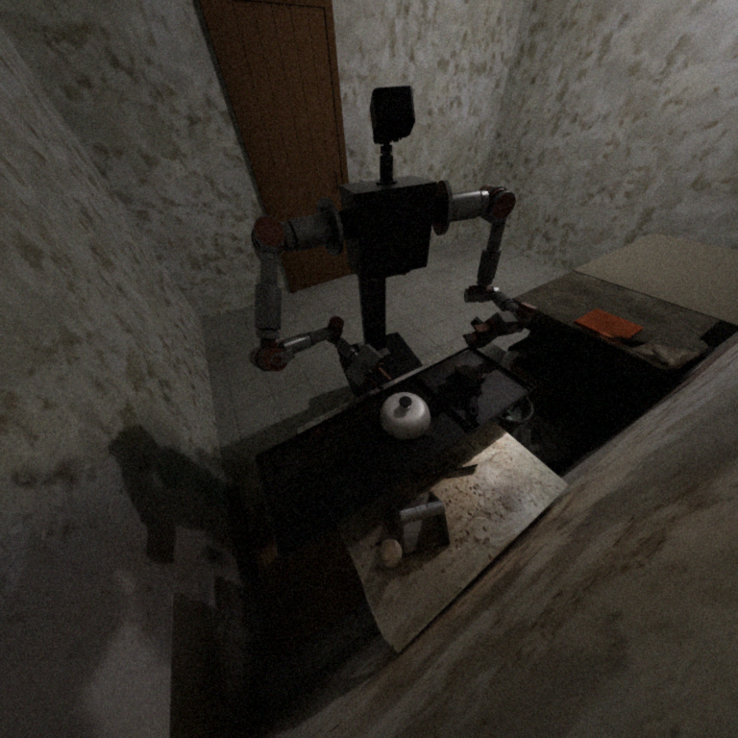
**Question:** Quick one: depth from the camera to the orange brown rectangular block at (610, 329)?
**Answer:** The range from the camera to the orange brown rectangular block at (610, 329) is 41.2 in.

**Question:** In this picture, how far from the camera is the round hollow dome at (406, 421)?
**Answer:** The camera sees the round hollow dome at (406, 421) at a depth of 27.2 in.

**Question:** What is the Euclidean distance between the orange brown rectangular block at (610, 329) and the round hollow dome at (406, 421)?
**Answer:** distance from the orange brown rectangular block at (610, 329) to the round hollow dome at (406, 421) is roughly 42.5 in

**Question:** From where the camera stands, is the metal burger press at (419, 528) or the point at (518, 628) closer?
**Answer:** Between the metal burger press at (419, 528) and the point at (518, 628), the one more in the foreground is the point at (518, 628).

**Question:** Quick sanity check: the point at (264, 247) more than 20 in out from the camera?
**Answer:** yes

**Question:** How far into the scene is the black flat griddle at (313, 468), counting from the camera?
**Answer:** The picture puts the black flat griddle at (313, 468) at a depth of 26.2 in.

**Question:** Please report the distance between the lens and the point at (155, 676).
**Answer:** The point at (155, 676) appears at a camera distance of 23.2 in.

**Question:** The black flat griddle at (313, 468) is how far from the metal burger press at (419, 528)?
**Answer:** The vector from the metal burger press at (419, 528) to the black flat griddle at (313, 468) has a length of 12.7 in.

